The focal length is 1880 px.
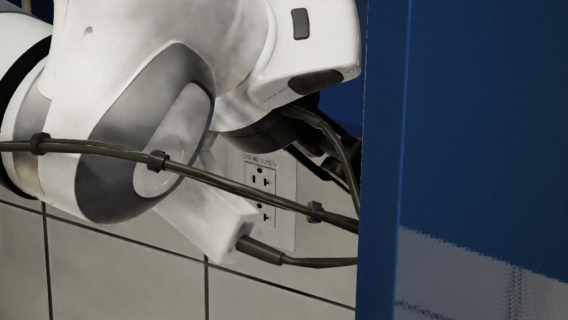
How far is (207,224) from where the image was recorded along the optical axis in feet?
3.747

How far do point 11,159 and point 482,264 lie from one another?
0.288m

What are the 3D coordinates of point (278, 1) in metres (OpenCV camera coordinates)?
(-0.003, -0.096, 1.138)

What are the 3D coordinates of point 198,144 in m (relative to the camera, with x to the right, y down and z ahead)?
(-0.049, -0.009, 1.070)

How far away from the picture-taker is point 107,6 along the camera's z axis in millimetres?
1013

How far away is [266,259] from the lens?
44.47 inches

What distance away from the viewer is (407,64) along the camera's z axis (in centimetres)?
76.1

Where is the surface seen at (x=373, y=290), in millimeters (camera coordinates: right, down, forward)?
(39, 57, 826)

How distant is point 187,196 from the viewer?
1.153 m

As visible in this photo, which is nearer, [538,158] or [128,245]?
[538,158]

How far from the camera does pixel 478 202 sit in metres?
0.891

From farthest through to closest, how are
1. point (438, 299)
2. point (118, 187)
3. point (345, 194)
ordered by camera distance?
point (345, 194) > point (118, 187) > point (438, 299)

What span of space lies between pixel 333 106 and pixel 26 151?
0.398 meters

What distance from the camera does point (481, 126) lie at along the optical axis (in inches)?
34.01

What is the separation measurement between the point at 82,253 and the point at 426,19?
132.8 cm

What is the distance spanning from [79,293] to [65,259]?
1.72 inches

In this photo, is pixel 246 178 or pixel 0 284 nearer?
pixel 246 178

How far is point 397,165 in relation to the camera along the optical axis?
0.787 metres

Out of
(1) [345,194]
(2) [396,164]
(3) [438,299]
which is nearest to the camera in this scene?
(2) [396,164]

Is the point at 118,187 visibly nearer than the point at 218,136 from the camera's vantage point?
Yes

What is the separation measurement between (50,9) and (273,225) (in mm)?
544

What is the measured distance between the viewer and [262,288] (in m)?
1.957

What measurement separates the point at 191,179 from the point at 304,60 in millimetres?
104
